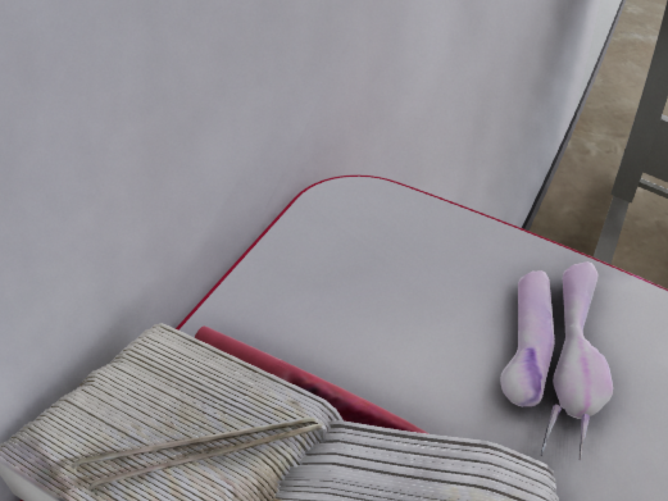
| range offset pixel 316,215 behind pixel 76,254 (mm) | 125 |
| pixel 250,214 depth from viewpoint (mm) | 325 |
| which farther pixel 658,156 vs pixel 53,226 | pixel 658,156 |
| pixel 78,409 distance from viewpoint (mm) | 221 |
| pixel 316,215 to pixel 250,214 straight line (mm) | 34 |
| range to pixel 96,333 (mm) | 246 |
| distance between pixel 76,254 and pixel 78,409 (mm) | 49 |
